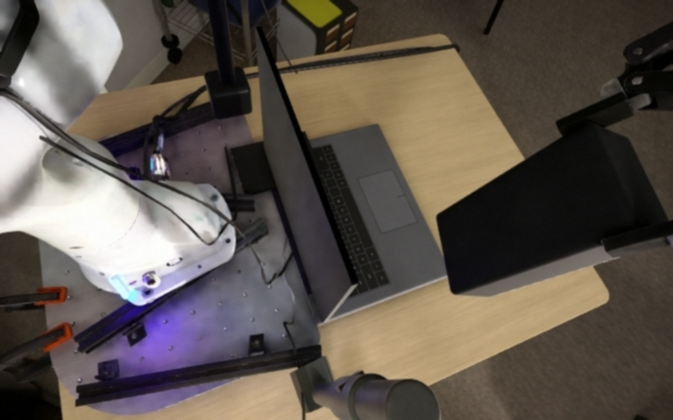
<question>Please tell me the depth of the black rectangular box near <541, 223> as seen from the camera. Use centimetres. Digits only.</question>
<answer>24.8</answer>
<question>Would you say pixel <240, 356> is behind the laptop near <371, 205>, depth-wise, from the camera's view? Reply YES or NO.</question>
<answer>NO</answer>
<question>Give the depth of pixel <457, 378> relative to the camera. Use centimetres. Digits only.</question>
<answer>131.6</answer>
